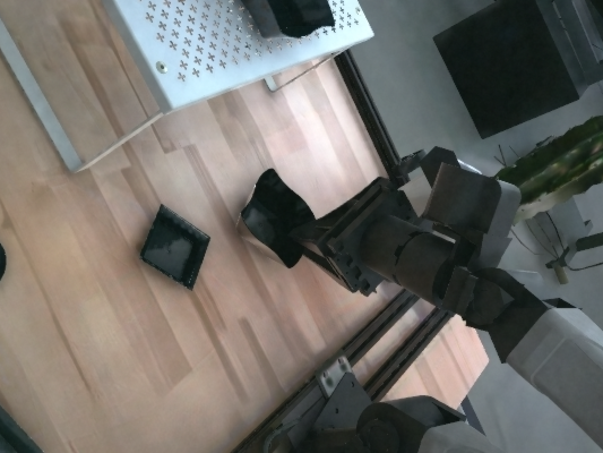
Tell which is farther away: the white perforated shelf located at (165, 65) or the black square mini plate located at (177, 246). The black square mini plate
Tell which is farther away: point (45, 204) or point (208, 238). Point (208, 238)
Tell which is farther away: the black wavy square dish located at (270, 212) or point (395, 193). The black wavy square dish located at (270, 212)
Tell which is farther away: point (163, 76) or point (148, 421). Point (148, 421)
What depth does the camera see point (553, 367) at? 46.0 cm
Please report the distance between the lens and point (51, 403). 49.5 cm
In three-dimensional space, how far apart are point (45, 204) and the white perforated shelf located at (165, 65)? 16.8 cm
